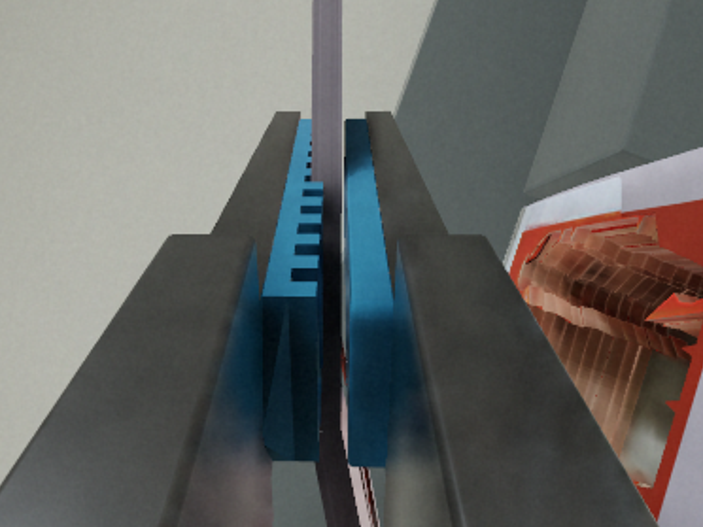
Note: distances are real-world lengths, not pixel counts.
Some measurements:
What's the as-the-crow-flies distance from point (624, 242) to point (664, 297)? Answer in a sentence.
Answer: The actual distance between point (624, 242) and point (664, 297) is close to 13.4 cm.
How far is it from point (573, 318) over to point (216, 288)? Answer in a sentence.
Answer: Between point (573, 318) and point (216, 288), the distance is 54.5 cm.
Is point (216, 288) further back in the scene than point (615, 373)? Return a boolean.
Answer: false
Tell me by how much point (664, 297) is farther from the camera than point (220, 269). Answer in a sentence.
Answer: Point (664, 297) is farther from the camera than point (220, 269) by 54.3 cm.
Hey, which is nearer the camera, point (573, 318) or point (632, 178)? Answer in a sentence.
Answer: Point (573, 318) and point (632, 178) differ in depth, and the closer of them is point (632, 178).
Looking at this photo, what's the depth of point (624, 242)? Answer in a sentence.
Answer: Point (624, 242) is at a depth of 48.0 cm.
